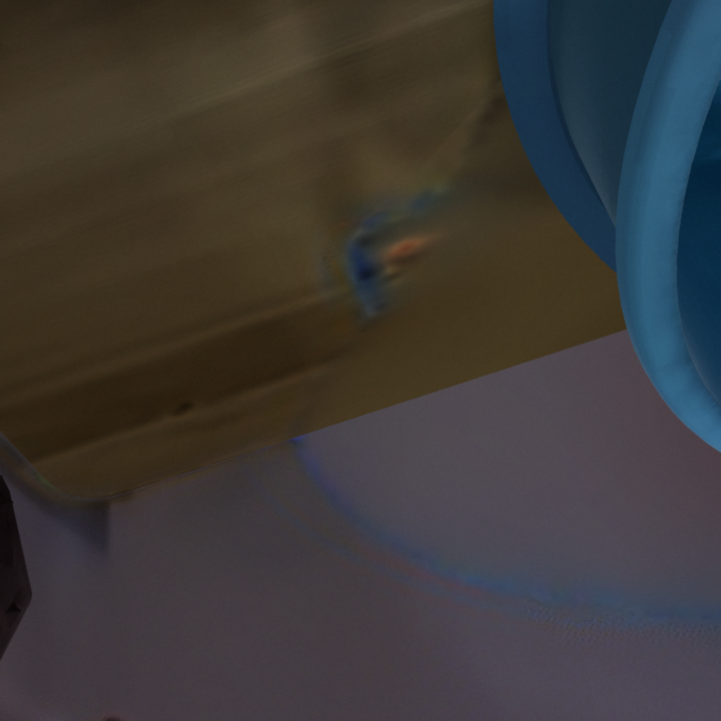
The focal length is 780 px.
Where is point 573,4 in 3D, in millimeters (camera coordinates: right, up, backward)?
(48, 80, -176)

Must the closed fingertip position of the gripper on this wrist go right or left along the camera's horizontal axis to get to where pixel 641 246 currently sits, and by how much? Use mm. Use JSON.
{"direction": "right", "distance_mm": 42}

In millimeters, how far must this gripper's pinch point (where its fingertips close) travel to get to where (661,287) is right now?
74

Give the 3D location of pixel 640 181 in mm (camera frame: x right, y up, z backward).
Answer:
(45, 29, -126)

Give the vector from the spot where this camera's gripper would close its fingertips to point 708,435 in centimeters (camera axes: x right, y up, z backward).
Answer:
(7.0, 0.5, -7.7)

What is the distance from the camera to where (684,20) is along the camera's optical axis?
111 millimetres

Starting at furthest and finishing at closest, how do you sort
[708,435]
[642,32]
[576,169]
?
[576,169]
[708,435]
[642,32]

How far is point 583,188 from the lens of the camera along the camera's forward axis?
0.730 ft

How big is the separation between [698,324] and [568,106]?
65mm

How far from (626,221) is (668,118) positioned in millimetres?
20

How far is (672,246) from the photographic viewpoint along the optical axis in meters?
0.135

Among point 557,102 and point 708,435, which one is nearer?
point 708,435

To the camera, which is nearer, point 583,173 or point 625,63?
point 625,63

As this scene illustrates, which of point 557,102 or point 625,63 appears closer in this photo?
point 625,63

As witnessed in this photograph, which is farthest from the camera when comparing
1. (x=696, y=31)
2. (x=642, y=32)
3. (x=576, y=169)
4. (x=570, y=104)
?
(x=576, y=169)

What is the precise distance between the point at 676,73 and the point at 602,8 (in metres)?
0.052

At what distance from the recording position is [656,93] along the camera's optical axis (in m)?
0.118

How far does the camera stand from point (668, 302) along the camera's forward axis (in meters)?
0.143

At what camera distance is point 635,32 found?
142 millimetres

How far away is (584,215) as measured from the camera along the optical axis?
23.0 cm

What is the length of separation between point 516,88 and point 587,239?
0.056m

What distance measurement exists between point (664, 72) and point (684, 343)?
0.183ft

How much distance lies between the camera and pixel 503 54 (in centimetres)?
19.9

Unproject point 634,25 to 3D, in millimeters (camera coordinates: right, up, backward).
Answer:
(50, 61, -142)

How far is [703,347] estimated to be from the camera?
0.192m
